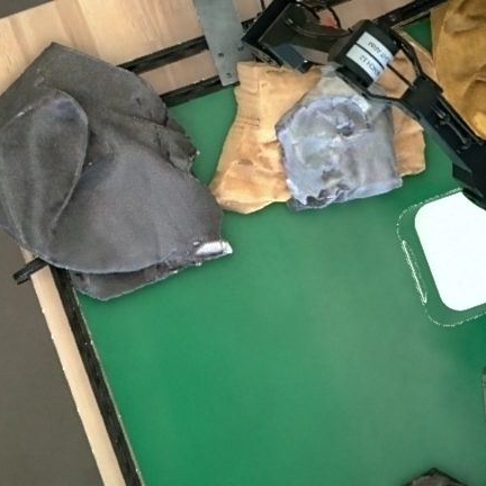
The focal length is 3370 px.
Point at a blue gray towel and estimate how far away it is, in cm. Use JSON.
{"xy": [324, 160], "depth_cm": 442.5}
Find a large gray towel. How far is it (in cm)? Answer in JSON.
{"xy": [132, 209], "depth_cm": 444.0}
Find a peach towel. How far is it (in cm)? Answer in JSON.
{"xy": [264, 89], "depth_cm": 444.0}
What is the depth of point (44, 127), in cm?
441.7
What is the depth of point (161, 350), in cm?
447.2
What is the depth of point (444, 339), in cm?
448.2
